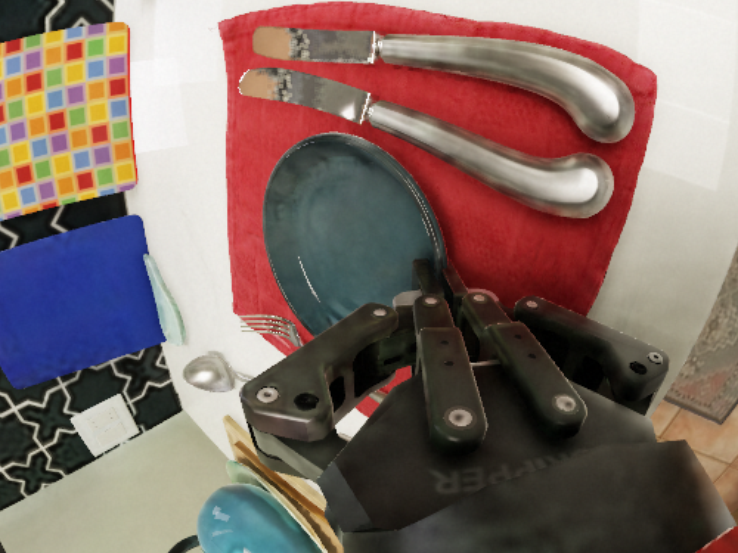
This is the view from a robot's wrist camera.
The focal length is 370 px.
Q: Who's farther from the camera here, the blue kettle near 257,552 or the blue cutting board near 71,286?
A: the blue cutting board
Q: Okay, the silver knife near 564,83 versus the spot at pixel 334,216: which one's closer to the camera?
A: the silver knife near 564,83
Q: Estimate how far from the lens the silver spoon near 220,375 is. (Unit: millimeters)
A: 428 mm
Q: How far would I have to move to get from the silver spoon near 220,375 to the silver knife near 564,83 in a straight line, in millimeters?
A: 455 mm
